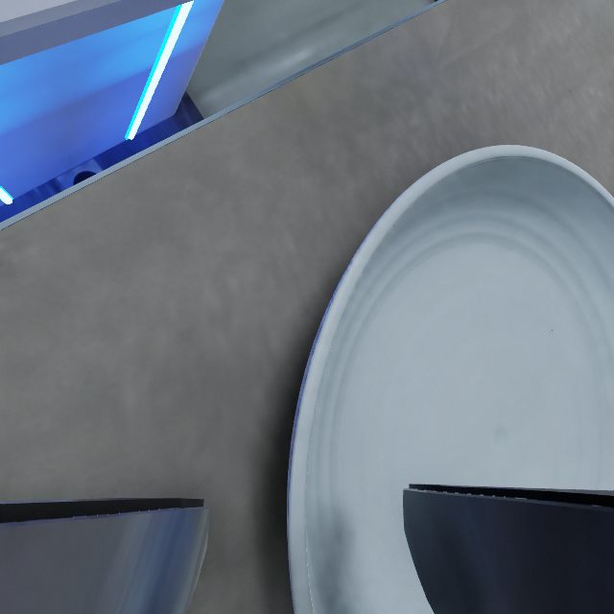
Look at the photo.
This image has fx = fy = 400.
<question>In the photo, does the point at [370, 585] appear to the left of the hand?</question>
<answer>no</answer>
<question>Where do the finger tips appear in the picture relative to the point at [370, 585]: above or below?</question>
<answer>above</answer>
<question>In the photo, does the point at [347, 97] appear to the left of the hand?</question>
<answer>no</answer>
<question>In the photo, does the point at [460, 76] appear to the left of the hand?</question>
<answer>no</answer>
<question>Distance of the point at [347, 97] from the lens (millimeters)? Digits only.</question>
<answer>129</answer>
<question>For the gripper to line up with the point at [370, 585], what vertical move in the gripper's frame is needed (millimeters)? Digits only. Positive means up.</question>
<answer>-35</answer>
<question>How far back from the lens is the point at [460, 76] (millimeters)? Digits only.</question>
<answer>158</answer>
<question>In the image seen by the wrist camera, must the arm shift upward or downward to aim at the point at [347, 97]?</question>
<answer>up</answer>
